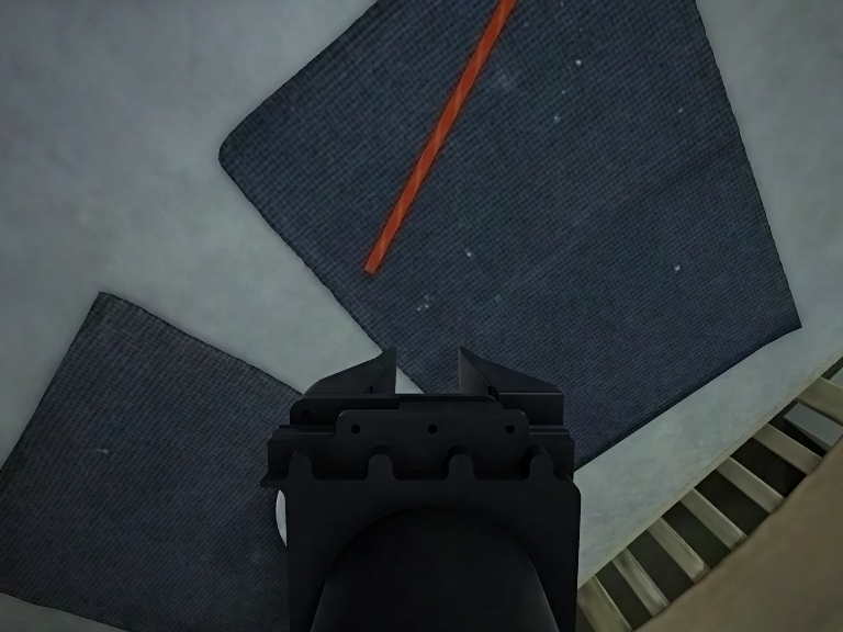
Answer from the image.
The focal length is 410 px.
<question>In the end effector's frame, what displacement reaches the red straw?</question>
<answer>Right: 29 mm; up: 173 mm; forward: 94 mm</answer>
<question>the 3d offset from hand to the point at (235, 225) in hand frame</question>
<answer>Left: 139 mm; up: 77 mm; forward: 107 mm</answer>
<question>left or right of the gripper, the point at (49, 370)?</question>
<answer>Left</answer>
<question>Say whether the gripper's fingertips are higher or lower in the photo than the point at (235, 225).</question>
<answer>Lower</answer>
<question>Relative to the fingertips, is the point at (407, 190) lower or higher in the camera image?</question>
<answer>Higher</answer>
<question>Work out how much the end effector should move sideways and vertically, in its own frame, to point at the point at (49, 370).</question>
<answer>Left: 292 mm; down: 33 mm</answer>
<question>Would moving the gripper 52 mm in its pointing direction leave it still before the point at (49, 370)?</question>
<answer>Yes</answer>
